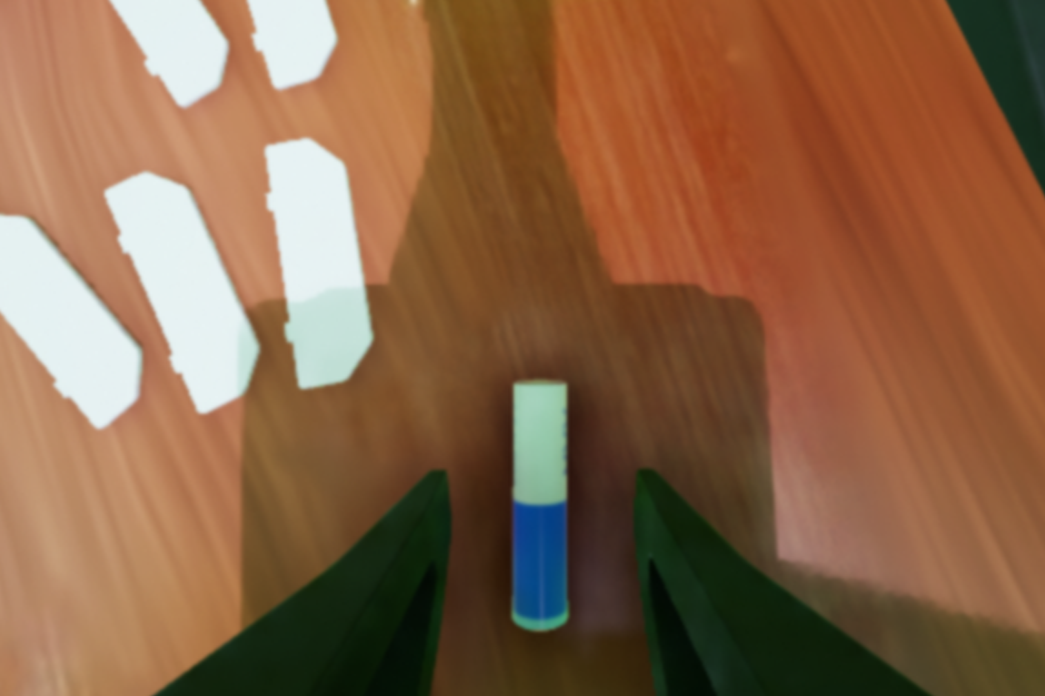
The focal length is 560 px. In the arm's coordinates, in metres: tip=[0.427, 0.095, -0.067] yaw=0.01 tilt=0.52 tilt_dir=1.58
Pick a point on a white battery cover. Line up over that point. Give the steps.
White battery cover: pixel (314, 227)
Where the gripper would land: (542, 483)
Gap right in the picture ≈ -0.047 m
Gap up in the picture ≈ 0.052 m
Picture right, in the arm's axes = (cos(yaw), sin(yaw)) = (cos(0.01), sin(0.01)) = (1.000, 0.010)
Picture up, in the arm's axes = (-sin(yaw), cos(yaw)) = (-0.010, 1.000)
Move = gap right * picture right + gap up * picture up = -0.047 * (1.000, 0.010) + 0.052 * (-0.010, 1.000) = (-0.048, 0.052) m
Target = tip + move = (0.427, 0.095) + (-0.048, 0.052) = (0.379, 0.147) m
Length of the move = sqrt((-0.048)^2 + 0.052^2) = 0.071 m
Already lined up (within 0.02 m)? 0.071 >= 0.02, so no
